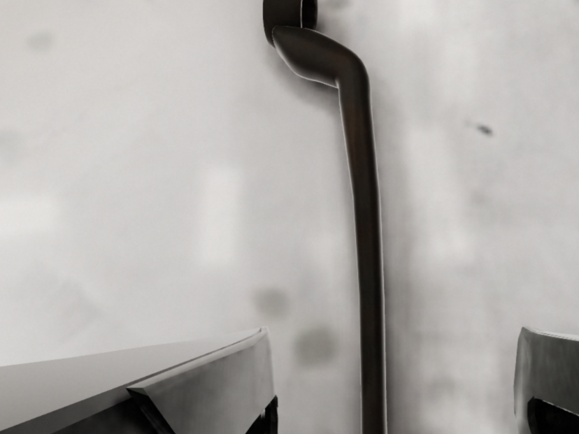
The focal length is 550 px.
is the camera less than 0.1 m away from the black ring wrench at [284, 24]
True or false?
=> false
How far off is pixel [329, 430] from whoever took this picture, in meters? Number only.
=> 0.131
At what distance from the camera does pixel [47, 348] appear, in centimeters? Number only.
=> 14.1
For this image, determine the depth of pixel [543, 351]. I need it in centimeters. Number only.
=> 7.3
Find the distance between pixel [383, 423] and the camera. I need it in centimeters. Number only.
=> 11.6
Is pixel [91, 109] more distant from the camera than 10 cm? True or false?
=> true
